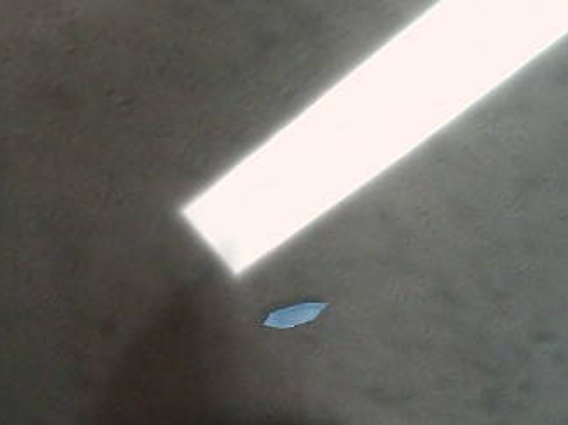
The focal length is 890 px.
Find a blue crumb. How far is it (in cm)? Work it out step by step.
Pixel: (295, 319)
Endpoints: (263, 324), (324, 306)
Span in pixels = √((324 - 263)² + (324 - 306)²) = 64 px
Physical span ≈ 1.2 cm
Depth = focal length · physical span / span in pixels = 890 · 1.2 / 64 = 16.7 cm
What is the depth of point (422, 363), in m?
0.177
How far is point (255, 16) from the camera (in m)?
0.157
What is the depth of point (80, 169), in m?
0.164
